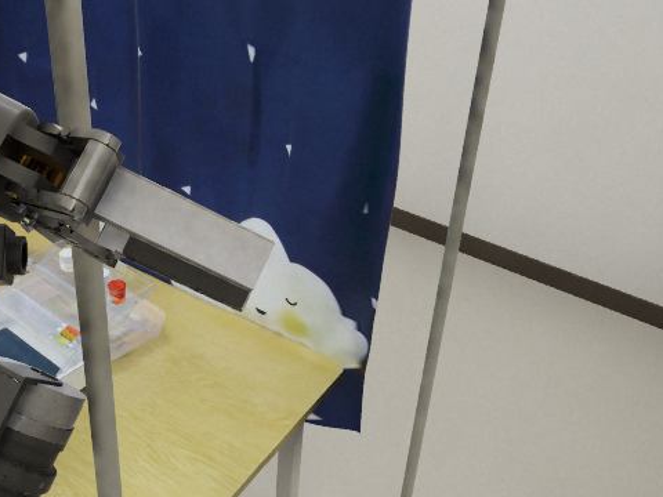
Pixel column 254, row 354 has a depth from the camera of 172 centimeters.
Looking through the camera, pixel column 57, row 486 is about 143 centimeters away.
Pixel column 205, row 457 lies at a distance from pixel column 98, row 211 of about 122 centimeters.
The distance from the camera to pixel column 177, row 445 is 152 centimeters.
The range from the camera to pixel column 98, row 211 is 34 centimeters.
